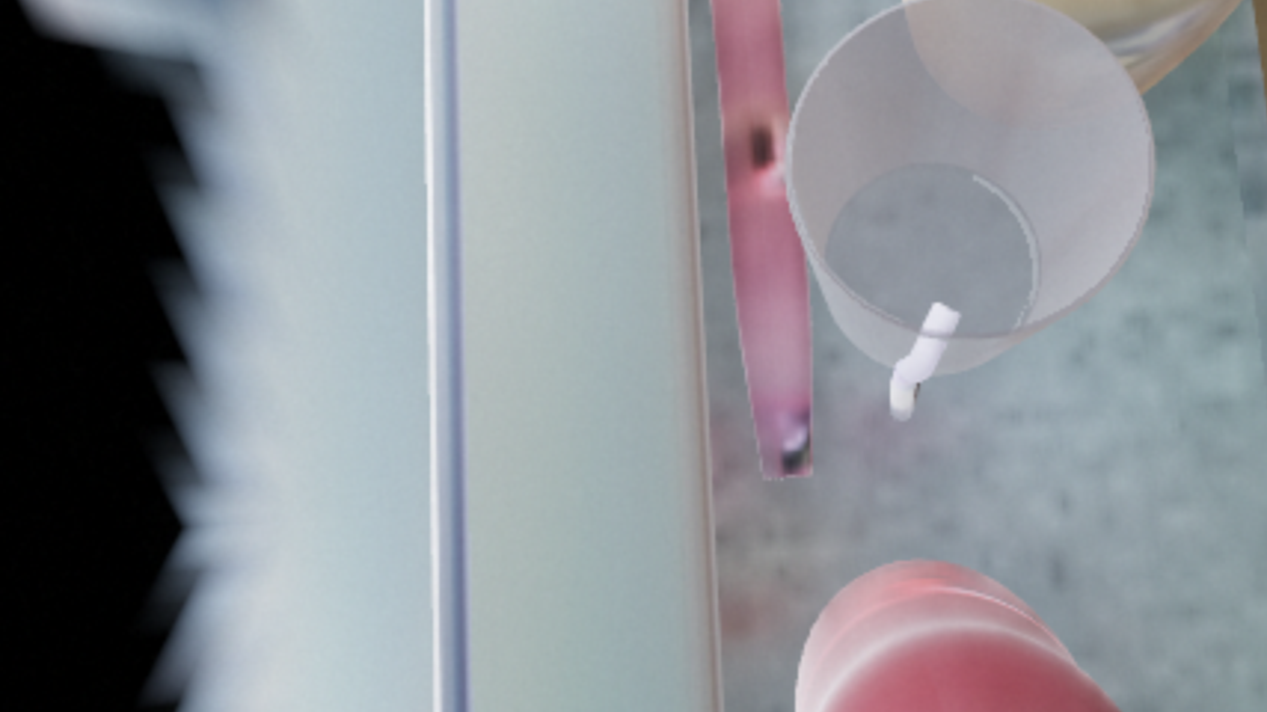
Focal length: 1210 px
Prompt: In the real world, how wide is the small translucent cup, in cm? Digits only.
Response: 5.2

Prompt: Can you tell how far the small translucent cup is from the camera, in cm? Digits only.
Response: 21.7

